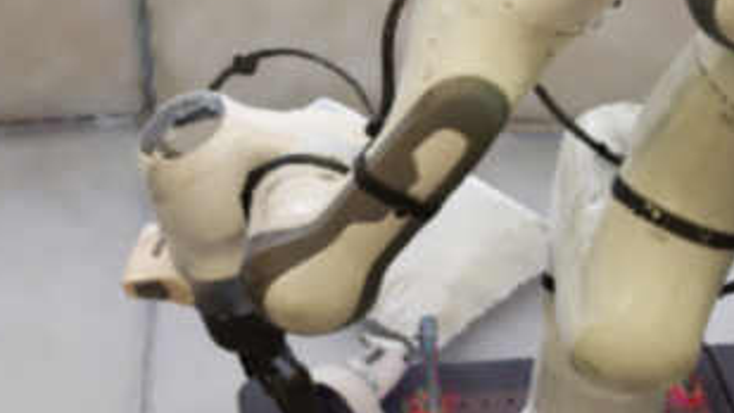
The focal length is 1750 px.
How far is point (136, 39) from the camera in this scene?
239.6cm

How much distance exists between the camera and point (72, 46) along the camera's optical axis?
2.36 m

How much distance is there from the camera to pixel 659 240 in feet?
4.08

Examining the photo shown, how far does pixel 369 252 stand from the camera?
1.21 metres

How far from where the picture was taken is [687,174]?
122.0 centimetres

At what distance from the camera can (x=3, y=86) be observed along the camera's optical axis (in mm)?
2379

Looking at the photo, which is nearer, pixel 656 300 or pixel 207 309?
pixel 656 300

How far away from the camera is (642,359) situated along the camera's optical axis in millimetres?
1250

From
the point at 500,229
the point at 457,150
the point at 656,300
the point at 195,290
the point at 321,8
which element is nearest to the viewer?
the point at 457,150

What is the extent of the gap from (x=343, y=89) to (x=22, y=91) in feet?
1.44

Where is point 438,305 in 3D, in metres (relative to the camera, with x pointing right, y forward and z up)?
(0.084, 2.076, -0.116)

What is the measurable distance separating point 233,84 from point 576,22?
4.305ft

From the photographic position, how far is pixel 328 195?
1208 millimetres

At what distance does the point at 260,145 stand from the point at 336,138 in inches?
2.23

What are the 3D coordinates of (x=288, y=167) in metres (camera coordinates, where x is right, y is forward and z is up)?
(-0.057, 1.271, 0.028)

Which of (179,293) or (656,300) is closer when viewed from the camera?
(656,300)

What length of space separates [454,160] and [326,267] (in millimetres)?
123

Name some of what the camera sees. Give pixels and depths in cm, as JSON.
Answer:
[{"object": "white ring", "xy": [369, 378], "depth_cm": 168.2}]
